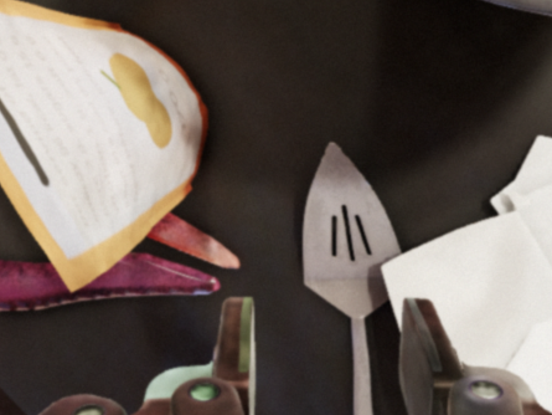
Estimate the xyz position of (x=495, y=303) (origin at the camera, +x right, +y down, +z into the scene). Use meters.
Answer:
(0.120, 0.052, 0.421)

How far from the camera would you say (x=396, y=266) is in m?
0.440

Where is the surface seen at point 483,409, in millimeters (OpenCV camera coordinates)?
(34, 33, 126)

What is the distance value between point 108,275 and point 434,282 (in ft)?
0.701

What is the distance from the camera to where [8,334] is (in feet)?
1.776

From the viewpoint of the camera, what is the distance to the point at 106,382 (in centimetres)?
53.0

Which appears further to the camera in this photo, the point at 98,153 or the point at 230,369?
the point at 98,153

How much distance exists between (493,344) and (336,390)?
115mm

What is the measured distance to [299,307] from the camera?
487mm

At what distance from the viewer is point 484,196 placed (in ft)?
1.468

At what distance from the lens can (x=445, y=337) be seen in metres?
0.155

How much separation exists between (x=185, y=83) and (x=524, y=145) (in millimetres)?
202

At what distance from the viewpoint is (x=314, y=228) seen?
1.492ft

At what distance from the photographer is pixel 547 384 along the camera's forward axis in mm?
410

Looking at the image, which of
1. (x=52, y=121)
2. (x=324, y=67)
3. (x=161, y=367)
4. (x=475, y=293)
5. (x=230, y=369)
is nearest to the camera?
(x=230, y=369)

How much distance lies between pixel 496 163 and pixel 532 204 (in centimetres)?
3.3

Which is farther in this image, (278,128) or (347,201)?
(278,128)
